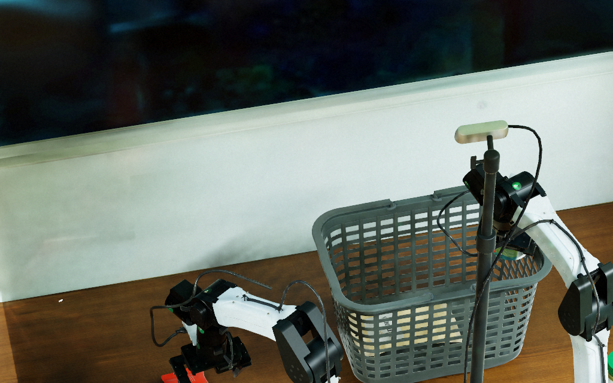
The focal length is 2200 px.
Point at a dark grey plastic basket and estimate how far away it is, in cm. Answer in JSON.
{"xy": [410, 356], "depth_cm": 435.8}
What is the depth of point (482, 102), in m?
4.58
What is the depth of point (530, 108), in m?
4.62
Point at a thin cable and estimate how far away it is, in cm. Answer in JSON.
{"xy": [467, 349], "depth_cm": 386.6}
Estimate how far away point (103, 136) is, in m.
4.46
